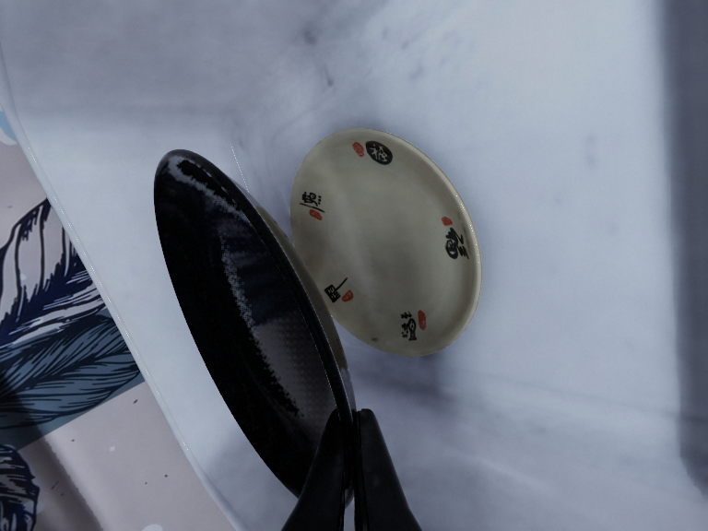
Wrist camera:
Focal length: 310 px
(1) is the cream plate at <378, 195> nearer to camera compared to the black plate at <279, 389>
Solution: No.
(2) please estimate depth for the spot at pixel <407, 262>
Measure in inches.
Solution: About 8.0 in.
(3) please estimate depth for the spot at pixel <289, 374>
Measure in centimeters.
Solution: About 13.9 cm.
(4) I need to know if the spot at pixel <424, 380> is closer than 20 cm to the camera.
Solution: No.
